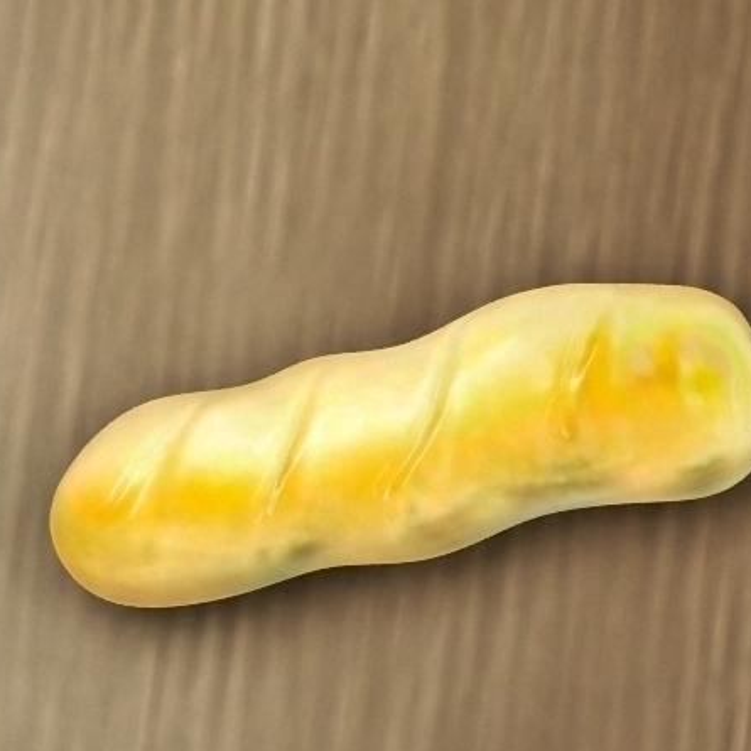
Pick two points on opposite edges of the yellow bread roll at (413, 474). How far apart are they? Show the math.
True span ≈ 2.9 cm
Opposite edges: (386, 349), (432, 556)
Span in the image = √((432 - 386)² + (556 - 349)²) = 212 px
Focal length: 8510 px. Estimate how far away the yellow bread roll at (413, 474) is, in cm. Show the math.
Distance = focal length × true span / span in the image = 8510 × 2.9 / 212 = 116.4 cm
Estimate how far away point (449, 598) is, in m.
1.19
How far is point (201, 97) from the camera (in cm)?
119.7
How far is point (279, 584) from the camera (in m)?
1.19
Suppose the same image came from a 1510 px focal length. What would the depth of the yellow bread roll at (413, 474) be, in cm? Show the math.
Distance = focal length × true span / span in the image = 1510 × 2.9 / 212 = 20.7 cm
